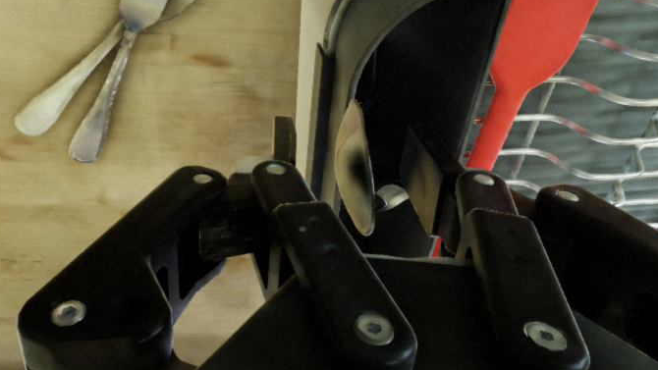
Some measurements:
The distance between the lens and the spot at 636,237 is 11.5 cm.
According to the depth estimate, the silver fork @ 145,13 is 28.7 cm from the camera.
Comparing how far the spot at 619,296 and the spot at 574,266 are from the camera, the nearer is the spot at 619,296.
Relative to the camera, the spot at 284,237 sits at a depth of 9.7 cm.
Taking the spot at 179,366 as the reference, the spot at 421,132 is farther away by 8.3 cm.
